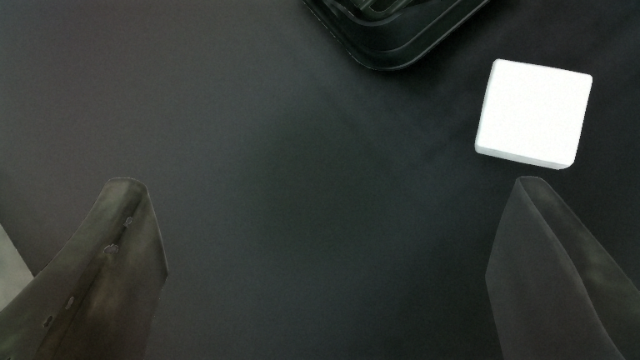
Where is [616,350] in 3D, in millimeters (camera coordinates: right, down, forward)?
(32, 19, 65)

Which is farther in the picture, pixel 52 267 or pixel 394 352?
pixel 394 352

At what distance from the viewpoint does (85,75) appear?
28.7 centimetres

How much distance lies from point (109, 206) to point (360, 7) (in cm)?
14.8

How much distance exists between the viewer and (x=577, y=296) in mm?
74

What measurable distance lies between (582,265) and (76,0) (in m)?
0.28

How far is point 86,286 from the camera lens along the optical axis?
0.08m

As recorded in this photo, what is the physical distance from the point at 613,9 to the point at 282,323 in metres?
0.18

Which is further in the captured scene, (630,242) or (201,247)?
(201,247)

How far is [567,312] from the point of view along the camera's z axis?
0.08m

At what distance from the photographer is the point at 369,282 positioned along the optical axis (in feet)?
0.80

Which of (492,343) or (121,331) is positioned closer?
(121,331)

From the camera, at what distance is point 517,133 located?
20.8 cm

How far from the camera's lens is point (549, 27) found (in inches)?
9.19

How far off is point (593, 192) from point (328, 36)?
123 mm

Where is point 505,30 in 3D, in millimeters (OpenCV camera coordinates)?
(74, -59, 238)

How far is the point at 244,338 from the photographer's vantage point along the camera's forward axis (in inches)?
10.11
